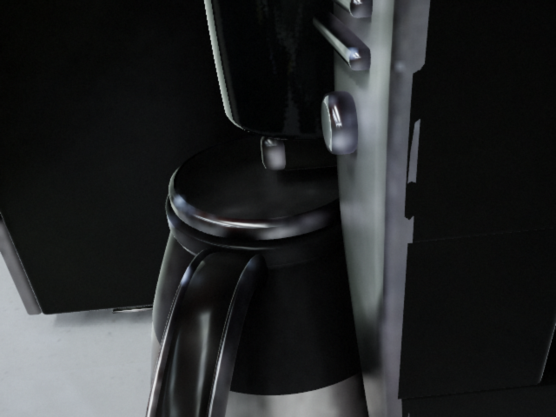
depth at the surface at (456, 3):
8.9 cm
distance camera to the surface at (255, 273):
17.7 cm
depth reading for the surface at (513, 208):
11.1 cm
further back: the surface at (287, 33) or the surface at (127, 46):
the surface at (127, 46)
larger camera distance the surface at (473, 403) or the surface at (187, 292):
the surface at (187, 292)
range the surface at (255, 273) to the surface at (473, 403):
7.6 cm
